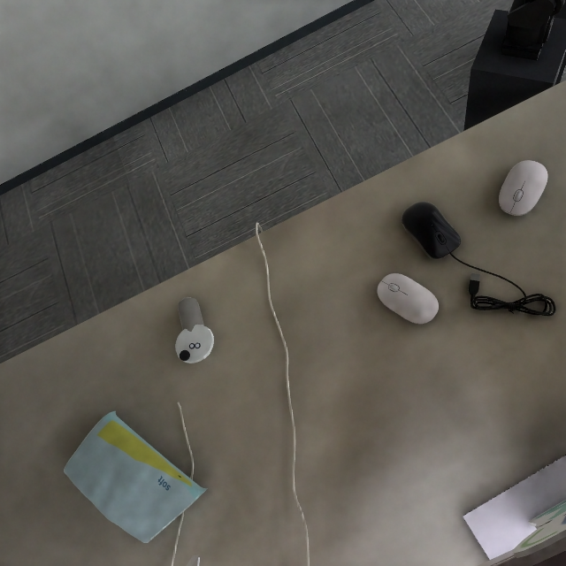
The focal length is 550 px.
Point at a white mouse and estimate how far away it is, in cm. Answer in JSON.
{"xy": [532, 186], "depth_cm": 84.6}
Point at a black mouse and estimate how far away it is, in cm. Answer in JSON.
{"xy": [425, 233], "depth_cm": 86.0}
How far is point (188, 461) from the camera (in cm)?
84.7
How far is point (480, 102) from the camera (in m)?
1.053
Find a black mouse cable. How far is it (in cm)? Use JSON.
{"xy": [512, 307], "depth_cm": 80.4}
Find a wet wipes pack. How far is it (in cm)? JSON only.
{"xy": [128, 469], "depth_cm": 79.0}
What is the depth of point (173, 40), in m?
1.877
